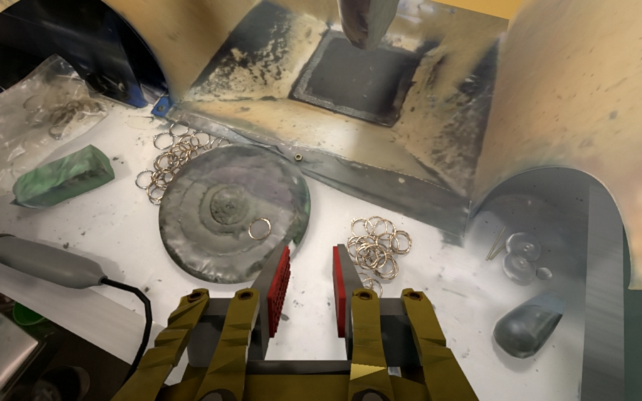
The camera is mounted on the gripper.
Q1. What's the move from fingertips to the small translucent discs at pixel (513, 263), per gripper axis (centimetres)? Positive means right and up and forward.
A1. [+16.5, -2.0, +3.7]

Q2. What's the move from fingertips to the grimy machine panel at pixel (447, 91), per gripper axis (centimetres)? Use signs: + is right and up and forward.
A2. [+16.1, +14.0, +17.0]

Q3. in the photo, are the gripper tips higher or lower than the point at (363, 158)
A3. lower

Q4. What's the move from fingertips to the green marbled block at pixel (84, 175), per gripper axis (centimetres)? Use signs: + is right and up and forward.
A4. [-20.3, +5.0, +6.8]

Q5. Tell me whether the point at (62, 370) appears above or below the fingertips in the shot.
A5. below

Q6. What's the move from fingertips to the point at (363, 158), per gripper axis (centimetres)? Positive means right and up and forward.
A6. [+5.0, +6.2, +10.2]

